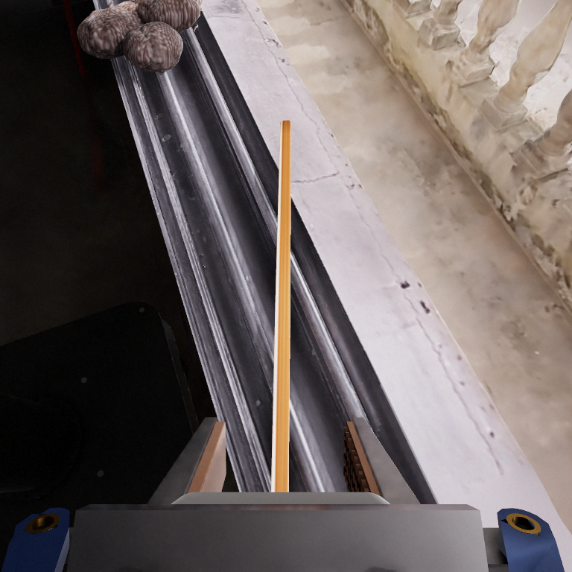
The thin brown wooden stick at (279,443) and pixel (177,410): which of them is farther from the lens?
Pixel (177,410).
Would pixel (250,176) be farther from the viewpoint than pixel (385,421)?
Yes.
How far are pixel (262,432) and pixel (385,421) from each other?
Roughly 2.4 inches.
